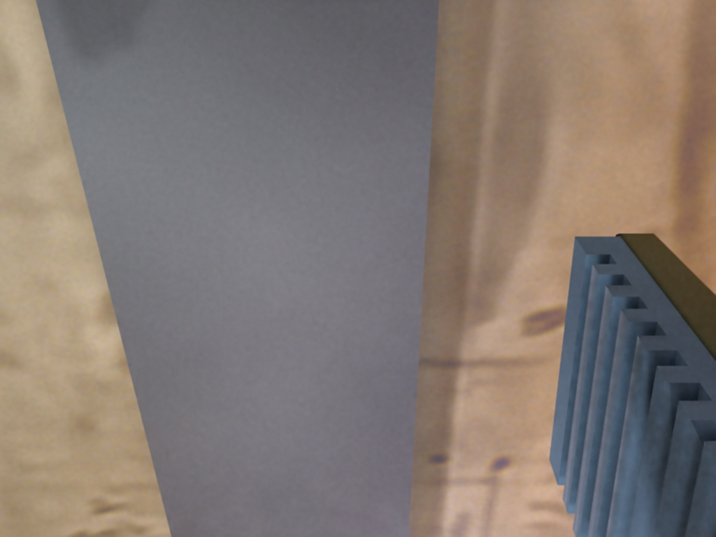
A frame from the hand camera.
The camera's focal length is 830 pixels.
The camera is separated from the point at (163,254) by five inches.
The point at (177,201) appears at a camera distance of five inches.
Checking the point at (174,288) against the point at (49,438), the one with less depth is the point at (174,288).
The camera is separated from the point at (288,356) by five inches.
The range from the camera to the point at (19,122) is five inches.
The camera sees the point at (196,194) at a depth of five inches.
